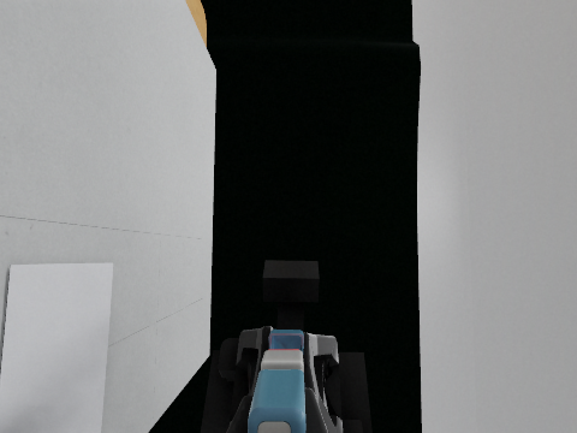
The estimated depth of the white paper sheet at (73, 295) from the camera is 23.9 centimeters.
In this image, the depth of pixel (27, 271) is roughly 19.8 centimeters.
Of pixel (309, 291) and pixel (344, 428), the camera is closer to pixel (344, 428).
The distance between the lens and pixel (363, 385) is 23.4 centimeters.
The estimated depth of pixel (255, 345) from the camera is 18.7 centimeters.
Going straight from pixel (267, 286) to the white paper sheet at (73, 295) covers 12.8 centimeters.
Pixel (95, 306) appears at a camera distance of 26.4 centimeters.
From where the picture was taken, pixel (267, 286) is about 27.6 centimeters away.
